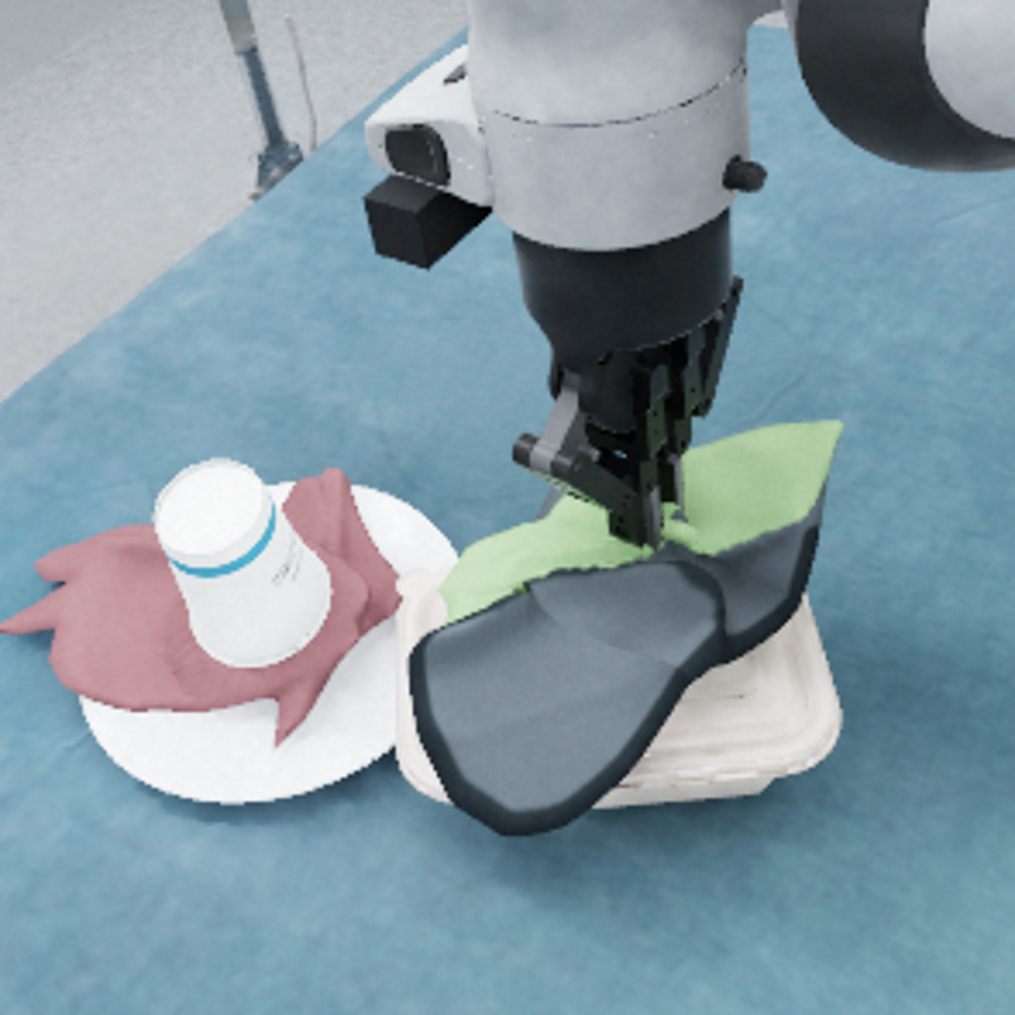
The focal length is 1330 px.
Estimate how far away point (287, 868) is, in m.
0.585
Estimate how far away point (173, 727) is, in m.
0.647
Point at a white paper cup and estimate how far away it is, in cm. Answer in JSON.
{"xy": [225, 521], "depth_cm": 58.9}
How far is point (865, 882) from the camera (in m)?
0.529
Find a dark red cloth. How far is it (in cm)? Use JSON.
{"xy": [94, 621], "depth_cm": 68.7}
